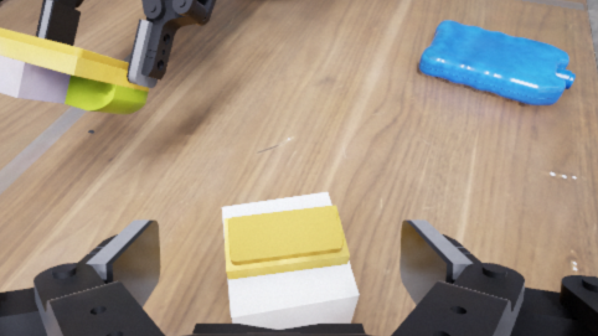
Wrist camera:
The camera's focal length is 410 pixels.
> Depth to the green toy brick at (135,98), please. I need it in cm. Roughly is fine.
25 cm
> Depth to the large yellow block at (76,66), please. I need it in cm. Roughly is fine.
20 cm
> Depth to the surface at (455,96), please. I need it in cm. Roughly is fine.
42 cm
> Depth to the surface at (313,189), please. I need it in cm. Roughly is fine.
34 cm
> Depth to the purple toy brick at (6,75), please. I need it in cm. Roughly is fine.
21 cm
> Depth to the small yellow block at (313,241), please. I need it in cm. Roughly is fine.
22 cm
